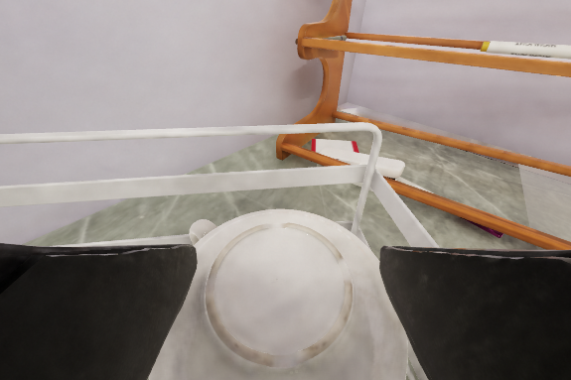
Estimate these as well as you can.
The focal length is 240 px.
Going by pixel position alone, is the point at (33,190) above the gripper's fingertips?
Yes
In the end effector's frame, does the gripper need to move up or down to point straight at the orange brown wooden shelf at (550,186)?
Down
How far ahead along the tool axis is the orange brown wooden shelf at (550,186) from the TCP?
178mm
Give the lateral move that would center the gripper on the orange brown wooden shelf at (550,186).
Right: 317mm
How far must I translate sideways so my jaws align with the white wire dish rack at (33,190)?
Left: 142mm
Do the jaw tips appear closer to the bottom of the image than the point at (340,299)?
No
